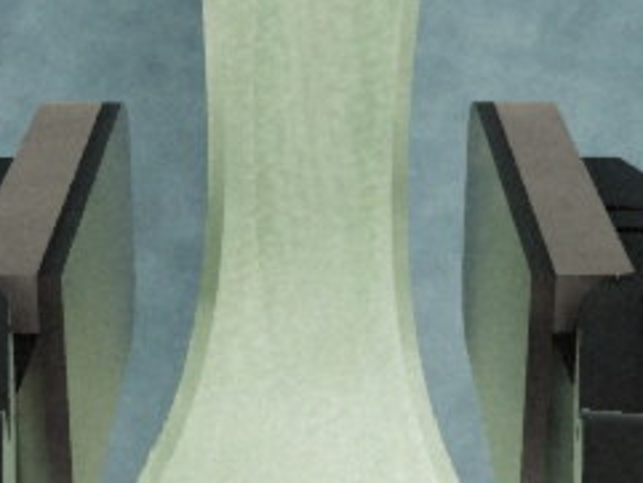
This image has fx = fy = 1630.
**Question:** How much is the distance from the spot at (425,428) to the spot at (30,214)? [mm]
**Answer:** That's roughly 49 millimeters.

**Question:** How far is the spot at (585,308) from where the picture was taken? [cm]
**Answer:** 9.6 centimeters or so.

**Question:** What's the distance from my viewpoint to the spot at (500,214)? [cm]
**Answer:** It's 11.7 centimeters away.

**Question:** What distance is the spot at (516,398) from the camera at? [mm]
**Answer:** The depth is 110 millimeters.

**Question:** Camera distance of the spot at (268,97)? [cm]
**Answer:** Somewhere near 13.6 centimeters.

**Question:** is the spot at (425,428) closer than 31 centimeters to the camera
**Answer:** Yes

